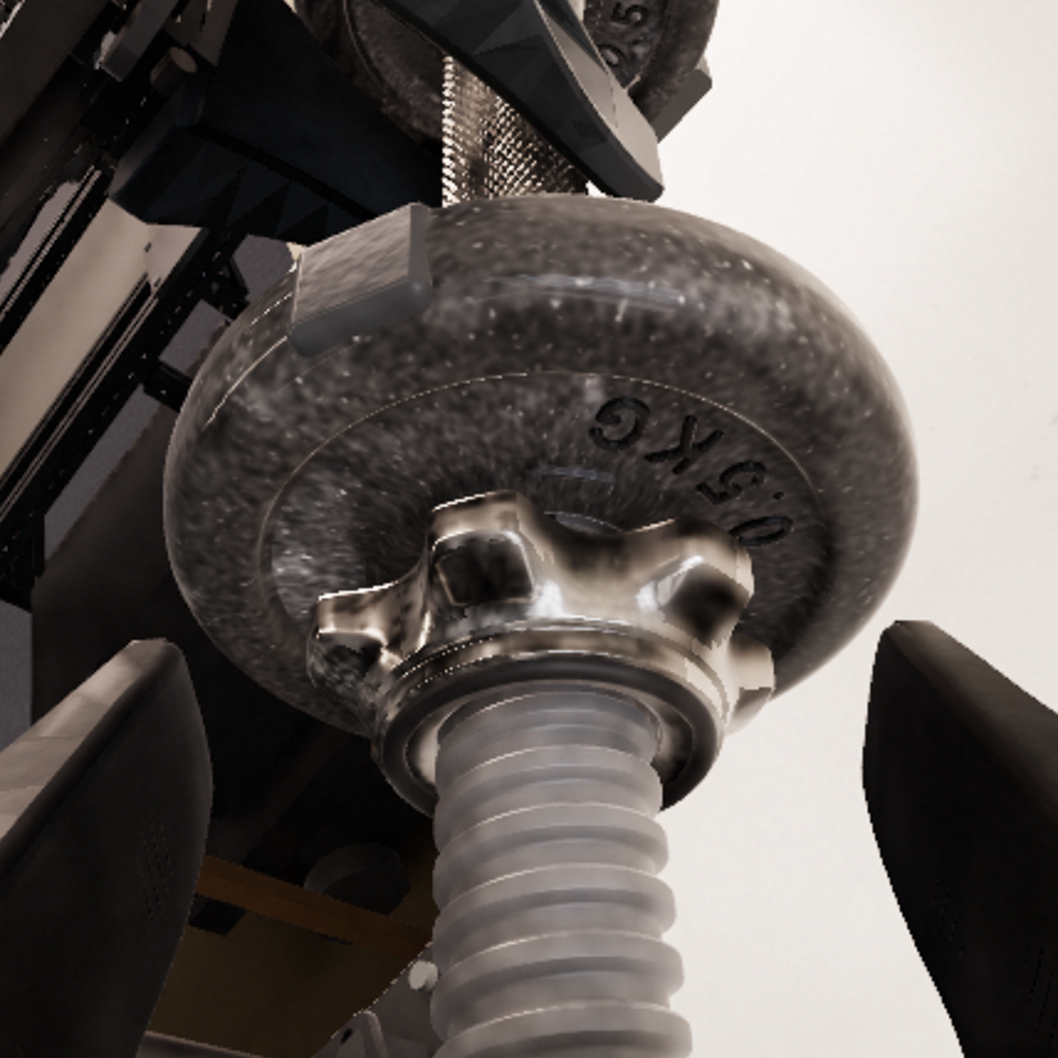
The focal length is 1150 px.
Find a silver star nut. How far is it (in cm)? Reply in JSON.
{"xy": [641, 604], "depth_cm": 11.7}
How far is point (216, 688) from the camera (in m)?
1.447
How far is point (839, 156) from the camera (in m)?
0.428
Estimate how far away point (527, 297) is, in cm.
10.9
